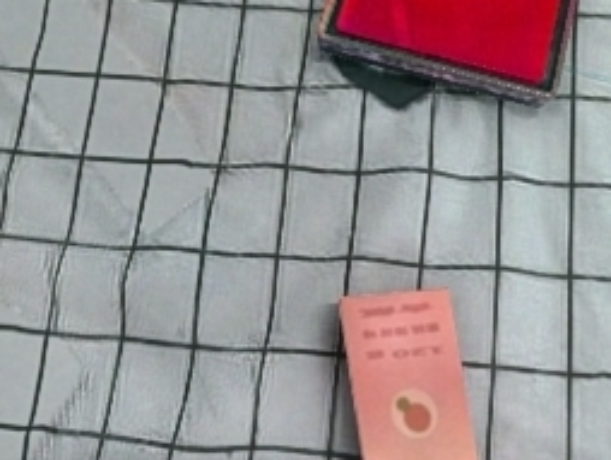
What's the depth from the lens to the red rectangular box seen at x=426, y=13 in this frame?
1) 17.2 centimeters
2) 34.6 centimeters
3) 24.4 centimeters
3)
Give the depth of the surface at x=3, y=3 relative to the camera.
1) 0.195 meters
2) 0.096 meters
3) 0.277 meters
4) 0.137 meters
3)
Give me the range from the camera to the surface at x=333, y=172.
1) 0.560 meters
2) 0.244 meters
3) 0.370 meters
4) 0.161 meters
2)
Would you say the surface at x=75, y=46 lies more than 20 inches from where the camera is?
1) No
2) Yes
1)
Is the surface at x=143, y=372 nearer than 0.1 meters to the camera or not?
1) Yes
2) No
2)
